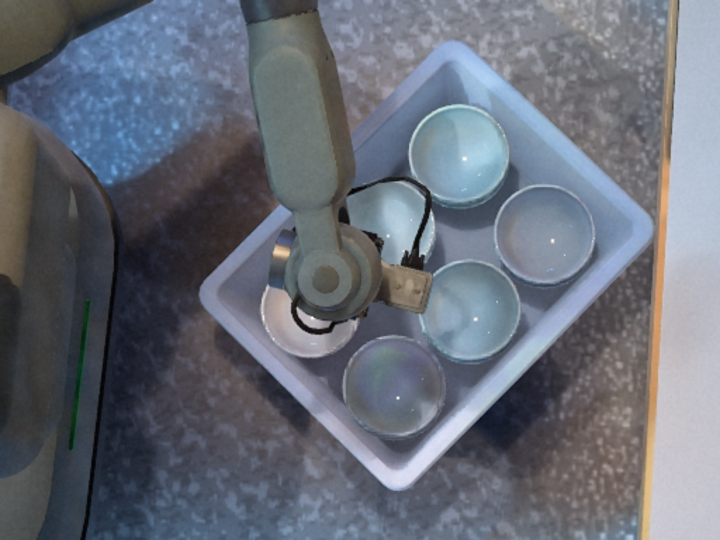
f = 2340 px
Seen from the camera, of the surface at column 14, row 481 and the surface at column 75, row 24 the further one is the surface at column 14, row 481.
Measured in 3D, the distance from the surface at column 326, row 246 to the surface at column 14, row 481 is 0.5 m.
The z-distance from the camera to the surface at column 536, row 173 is 2.6 m.
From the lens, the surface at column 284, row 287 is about 2.2 m away.
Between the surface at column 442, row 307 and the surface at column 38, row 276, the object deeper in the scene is the surface at column 442, row 307.
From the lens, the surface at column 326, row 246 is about 2.2 m away.
